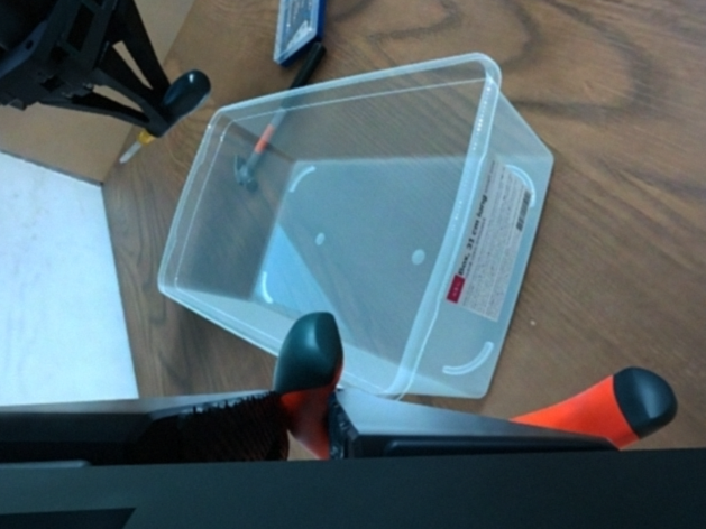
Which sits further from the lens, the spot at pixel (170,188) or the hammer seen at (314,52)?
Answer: the spot at pixel (170,188)
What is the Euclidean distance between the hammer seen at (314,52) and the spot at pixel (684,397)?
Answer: 18.3 in
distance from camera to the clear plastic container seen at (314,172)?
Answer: 19.1 in
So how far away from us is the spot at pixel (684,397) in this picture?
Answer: 9.1 in
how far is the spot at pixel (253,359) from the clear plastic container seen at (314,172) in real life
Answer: 7.8 in
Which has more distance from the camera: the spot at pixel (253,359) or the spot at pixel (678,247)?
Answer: the spot at pixel (253,359)
